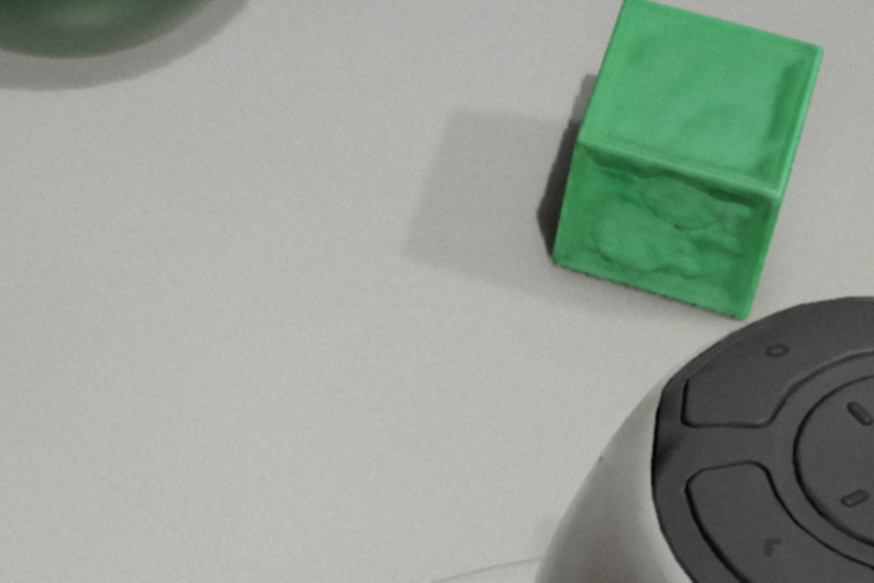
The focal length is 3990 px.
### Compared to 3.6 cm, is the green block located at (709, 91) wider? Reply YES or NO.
YES

